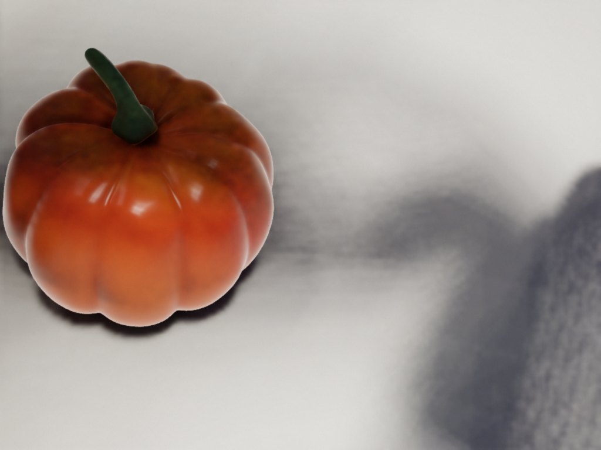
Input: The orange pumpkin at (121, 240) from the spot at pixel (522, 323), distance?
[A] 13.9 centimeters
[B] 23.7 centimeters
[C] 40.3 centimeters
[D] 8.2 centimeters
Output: [A] 13.9 centimeters
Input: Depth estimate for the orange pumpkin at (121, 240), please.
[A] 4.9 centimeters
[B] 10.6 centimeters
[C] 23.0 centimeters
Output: [C] 23.0 centimeters
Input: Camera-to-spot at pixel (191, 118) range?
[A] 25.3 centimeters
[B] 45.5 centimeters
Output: [A] 25.3 centimeters
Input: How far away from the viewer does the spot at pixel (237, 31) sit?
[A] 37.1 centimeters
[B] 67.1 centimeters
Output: [A] 37.1 centimeters
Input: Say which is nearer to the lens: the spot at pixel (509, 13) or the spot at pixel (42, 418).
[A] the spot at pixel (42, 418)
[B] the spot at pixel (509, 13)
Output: [A] the spot at pixel (42, 418)
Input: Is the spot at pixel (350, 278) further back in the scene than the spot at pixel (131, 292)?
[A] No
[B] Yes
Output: [B] Yes
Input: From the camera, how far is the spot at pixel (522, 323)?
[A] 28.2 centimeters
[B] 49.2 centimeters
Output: [A] 28.2 centimeters
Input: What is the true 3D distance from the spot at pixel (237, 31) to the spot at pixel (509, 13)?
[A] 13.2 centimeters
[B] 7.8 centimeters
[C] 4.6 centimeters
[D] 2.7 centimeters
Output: [A] 13.2 centimeters
